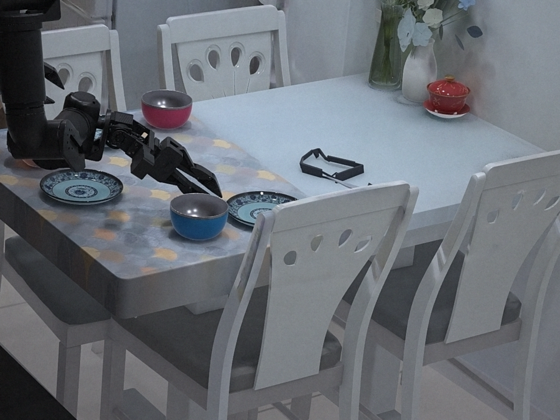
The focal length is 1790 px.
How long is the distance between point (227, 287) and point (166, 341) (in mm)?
311

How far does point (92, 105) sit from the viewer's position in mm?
3709

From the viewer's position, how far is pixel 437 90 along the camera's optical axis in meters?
4.46

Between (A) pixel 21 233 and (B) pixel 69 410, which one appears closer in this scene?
(A) pixel 21 233

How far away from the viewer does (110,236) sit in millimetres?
3713

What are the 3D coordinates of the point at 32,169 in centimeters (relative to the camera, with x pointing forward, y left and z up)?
(399.5, 55.2, 8.9)

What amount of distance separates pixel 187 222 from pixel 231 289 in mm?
165

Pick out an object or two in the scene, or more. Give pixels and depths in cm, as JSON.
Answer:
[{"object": "red bowl", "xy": [153, 107], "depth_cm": 423.8}, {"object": "green glass vase", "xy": [390, 80], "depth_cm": 463.4}, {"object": "red container", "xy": [446, 85], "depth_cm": 446.2}, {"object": "blue floral plate", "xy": [84, 193], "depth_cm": 389.1}, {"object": "white chair", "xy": [244, 30], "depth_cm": 465.5}, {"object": "blue bowl", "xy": [207, 216], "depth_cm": 378.9}]

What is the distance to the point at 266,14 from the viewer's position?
4685 mm

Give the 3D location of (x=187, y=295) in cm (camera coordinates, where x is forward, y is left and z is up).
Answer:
(364.6, 18.8, -17.4)

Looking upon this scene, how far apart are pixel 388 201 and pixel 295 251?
0.726ft

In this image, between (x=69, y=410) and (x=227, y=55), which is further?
(x=227, y=55)

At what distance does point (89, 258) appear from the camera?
11.903 feet

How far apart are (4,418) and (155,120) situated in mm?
812

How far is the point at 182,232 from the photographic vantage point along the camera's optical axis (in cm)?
371.2

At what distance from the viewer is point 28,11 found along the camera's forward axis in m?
3.43

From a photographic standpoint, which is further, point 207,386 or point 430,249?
point 430,249

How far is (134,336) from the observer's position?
13.293 feet
